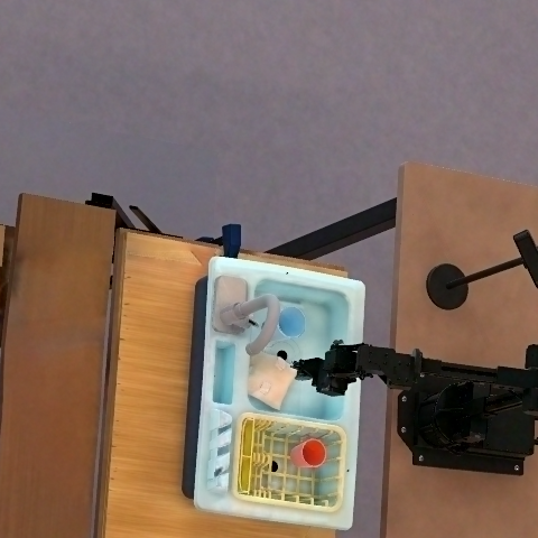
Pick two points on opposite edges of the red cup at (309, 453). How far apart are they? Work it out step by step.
True size ≈ 5.5 cm
Edges: (290, 453), (326, 453)
Apparent size = 326 - 290 = 36 px
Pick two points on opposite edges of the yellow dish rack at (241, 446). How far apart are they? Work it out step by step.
True size ≈ 13.5 cm
Edges: (283, 506), (295, 419)
Apparent size = √((295 - 283)² + (506 - 419)²) = 88 px
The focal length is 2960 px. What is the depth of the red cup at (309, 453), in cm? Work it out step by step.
Depth = focal length · true size / apparent size = 2960 · 5.5 / 36 = 452.2 cm
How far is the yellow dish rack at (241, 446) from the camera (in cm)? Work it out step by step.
Depth = focal length · true size / apparent size = 2960 · 13.5 / 88 = 454.1 cm
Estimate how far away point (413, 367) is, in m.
4.35
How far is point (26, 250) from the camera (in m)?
4.33
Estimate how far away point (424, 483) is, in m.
4.71
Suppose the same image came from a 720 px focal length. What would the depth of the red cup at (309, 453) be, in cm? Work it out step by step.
Depth = focal length · true size / apparent size = 720 · 5.5 / 36 = 110.0 cm
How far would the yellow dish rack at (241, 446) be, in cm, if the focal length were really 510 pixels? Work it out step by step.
Depth = focal length · true size / apparent size = 510 · 13.5 / 88 = 78.2 cm
